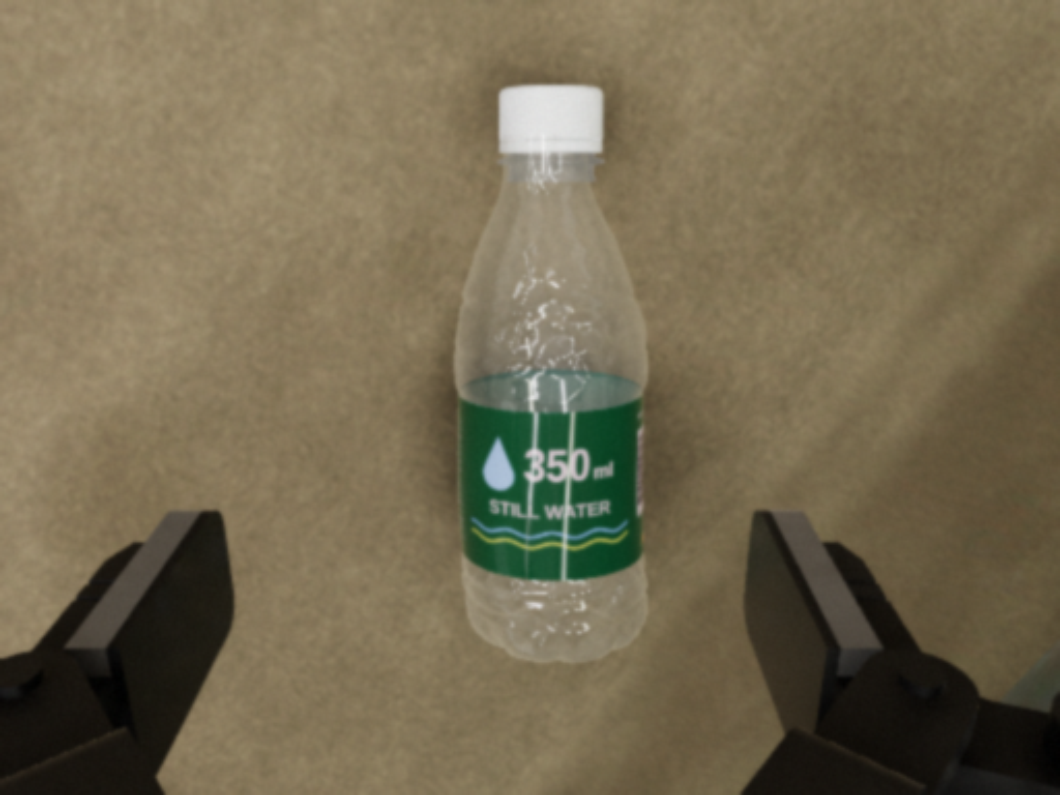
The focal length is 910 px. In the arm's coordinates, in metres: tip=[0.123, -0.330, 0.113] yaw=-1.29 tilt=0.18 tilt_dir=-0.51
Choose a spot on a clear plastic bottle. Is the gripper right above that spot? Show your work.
Clear plastic bottle: pixel (531, 413)
Going straight down, the gripper lands at: (447, 349)
Offset right in the image ≈ 0.022 m
Offset up in the image ≈ -0.008 m
Image right, in the arm's axes = (cos(yaw), sin(yaw)) = (cos(-1.29), sin(-1.29)) = (0.277, -0.961)
Image up, in the arm's axes = (-sin(yaw), cos(yaw)) = (0.961, 0.277)
Move = offset right · image right + offset up · image up = 0.022 · (0.277, -0.961) + (-0.008) · (0.961, 0.277) = (-0.002, -0.023) m
Goal = tip + move = (0.123, -0.330) + (-0.002, -0.023) = (0.121, -0.353) m
Distance to move = √((-0.002)² + (-0.023)²) = 0.023 m
Lined up (within 0.02 m)? 0.023 ≥ 0.02, so no
